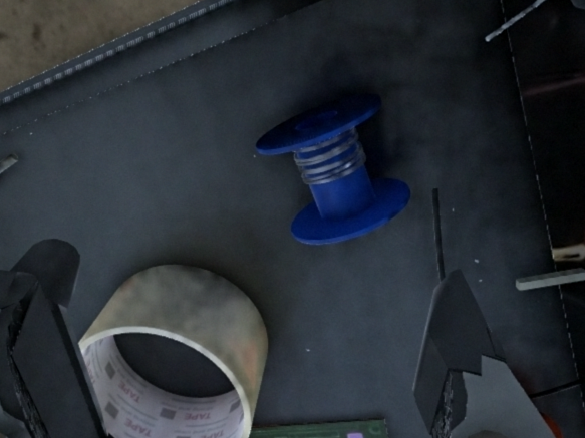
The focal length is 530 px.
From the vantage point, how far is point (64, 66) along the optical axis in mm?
132

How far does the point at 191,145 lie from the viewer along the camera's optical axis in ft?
0.76

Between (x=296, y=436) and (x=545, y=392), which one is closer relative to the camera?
(x=545, y=392)

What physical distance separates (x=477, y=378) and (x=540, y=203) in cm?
14.6

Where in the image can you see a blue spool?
[330,127]

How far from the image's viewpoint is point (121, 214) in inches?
9.79

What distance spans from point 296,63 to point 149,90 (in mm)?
63

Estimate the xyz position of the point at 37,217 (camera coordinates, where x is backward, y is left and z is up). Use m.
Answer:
(-0.255, 0.124, 0.000)

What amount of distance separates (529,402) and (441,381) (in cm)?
1.6

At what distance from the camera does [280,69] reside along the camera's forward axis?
212 millimetres

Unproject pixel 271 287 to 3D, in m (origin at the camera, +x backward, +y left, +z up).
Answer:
(-0.256, 0.011, -0.033)

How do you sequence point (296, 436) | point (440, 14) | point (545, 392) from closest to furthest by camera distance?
point (440, 14) < point (545, 392) < point (296, 436)

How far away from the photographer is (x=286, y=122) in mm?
211

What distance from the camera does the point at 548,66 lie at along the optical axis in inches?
7.59

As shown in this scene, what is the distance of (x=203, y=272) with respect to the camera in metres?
0.25

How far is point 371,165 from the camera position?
225mm

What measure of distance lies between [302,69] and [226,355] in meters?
0.12

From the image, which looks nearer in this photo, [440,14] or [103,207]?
[440,14]
